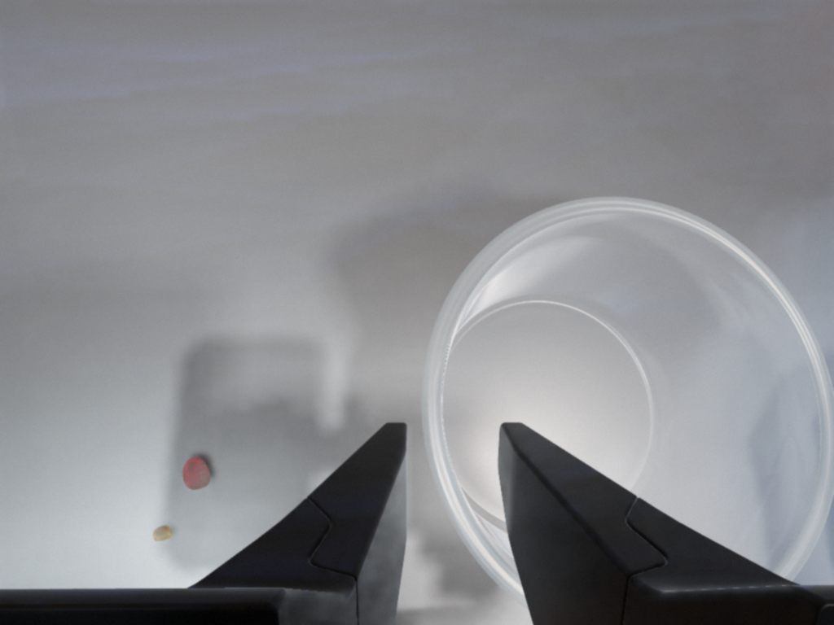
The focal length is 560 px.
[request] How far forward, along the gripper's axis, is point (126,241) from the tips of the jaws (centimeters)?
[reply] Roughly 8.6 cm.
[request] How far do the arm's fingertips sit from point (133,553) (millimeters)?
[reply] 115 mm away.
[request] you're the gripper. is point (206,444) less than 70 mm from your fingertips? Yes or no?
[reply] No
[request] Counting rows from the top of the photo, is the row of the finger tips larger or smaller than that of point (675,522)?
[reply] The row number is smaller for the finger tips.
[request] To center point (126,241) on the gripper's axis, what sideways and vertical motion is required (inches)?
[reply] You'd move 4.0 in left and 1.0 in up.
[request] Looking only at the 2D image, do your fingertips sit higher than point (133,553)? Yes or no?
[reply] Yes.
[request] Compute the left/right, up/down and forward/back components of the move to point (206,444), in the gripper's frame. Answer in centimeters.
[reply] The gripper should go 7.2 cm left, 3.3 cm down and 5.8 cm forward.
